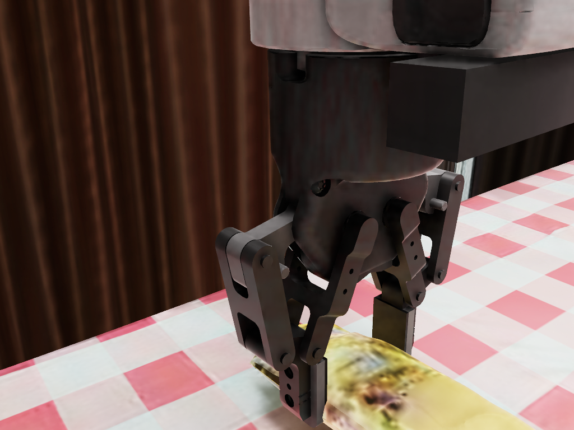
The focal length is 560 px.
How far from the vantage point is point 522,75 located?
0.164 m

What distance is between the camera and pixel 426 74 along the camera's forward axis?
0.154 metres

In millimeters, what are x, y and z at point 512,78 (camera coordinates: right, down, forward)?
(65, -39, 161)

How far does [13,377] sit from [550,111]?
0.321 metres

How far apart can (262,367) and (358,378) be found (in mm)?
53

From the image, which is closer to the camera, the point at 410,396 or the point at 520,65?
the point at 520,65

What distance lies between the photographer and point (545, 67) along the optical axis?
0.172m

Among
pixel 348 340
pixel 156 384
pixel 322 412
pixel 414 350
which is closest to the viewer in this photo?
pixel 322 412

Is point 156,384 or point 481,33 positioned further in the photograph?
point 156,384

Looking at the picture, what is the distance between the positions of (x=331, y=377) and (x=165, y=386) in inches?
4.49

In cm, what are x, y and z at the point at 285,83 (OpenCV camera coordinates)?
(-0.1, -5.0, 21.1)

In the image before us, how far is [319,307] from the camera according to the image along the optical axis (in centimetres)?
23.7

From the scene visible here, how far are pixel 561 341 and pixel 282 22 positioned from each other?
292 mm

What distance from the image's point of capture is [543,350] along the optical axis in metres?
0.358

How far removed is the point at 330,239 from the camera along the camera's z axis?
23.0 cm

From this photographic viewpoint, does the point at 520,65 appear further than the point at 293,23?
No

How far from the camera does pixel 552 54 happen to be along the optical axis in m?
0.173

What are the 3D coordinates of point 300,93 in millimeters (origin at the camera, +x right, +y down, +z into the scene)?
(5, -45, 206)

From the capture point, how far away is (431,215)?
29.2 cm

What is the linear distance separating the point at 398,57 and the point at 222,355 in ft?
0.757

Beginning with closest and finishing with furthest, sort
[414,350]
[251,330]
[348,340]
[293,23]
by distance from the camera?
[293,23], [251,330], [348,340], [414,350]

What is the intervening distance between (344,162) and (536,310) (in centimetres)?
26.7

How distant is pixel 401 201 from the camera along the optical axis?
0.813 feet
